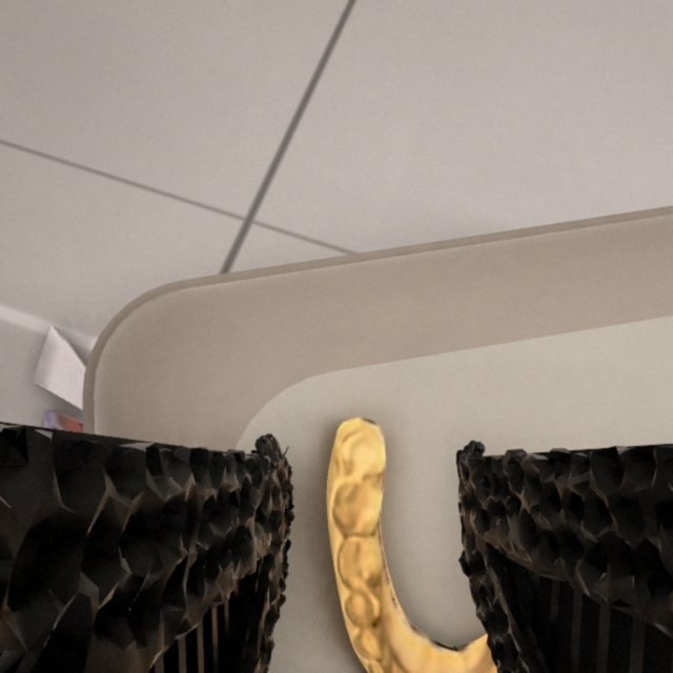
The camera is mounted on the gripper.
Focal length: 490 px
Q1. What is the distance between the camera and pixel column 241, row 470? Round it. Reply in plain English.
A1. Pixel column 241, row 470 sits about 5 centimetres away.

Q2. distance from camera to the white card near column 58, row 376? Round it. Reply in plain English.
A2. The depth is 25 centimetres.

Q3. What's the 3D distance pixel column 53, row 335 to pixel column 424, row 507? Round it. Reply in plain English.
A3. My estimate is 22 centimetres.

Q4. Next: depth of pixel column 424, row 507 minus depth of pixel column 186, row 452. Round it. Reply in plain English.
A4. 8 centimetres more distance.

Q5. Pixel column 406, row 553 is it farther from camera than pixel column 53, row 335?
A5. no

